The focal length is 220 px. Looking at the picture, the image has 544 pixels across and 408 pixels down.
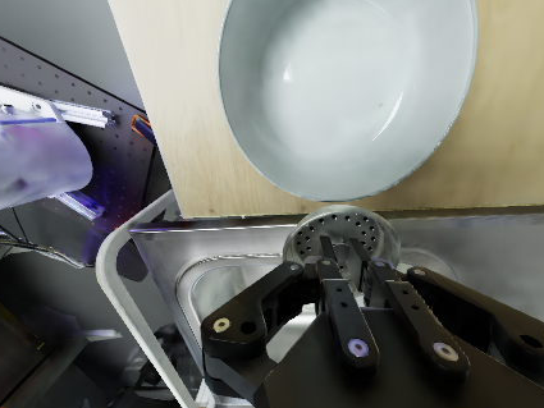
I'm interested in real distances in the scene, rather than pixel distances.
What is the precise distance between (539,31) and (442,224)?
19.9cm

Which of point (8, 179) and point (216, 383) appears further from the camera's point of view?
point (8, 179)

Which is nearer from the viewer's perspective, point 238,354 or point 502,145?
point 238,354

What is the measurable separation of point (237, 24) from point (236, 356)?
0.644 ft

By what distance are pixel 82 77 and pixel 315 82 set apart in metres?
0.418

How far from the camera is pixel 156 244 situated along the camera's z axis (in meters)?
0.343

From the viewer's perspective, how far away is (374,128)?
21.8 cm

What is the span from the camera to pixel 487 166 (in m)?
0.227

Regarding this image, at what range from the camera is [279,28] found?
194 millimetres

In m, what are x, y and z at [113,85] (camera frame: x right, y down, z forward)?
(-0.262, -0.199, 0.407)

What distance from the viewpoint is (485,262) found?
28.4 centimetres

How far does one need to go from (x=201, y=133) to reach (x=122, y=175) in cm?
30.3

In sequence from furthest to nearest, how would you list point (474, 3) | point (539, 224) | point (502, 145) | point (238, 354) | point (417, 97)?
point (539, 224), point (502, 145), point (417, 97), point (474, 3), point (238, 354)

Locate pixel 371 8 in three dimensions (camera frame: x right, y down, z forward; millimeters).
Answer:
(83, -159, 179)

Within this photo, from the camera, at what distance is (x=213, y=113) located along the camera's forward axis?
245 mm

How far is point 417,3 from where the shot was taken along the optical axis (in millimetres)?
157

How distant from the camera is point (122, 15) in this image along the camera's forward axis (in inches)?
8.65

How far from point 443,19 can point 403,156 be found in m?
0.095

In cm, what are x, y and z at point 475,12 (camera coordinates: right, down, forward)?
(12.4, -11.5, 12.7)

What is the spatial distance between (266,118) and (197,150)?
0.092 metres

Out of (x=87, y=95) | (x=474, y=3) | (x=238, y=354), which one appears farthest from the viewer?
(x=87, y=95)

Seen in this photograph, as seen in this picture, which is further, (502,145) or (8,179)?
(8,179)

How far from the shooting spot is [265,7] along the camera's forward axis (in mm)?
173
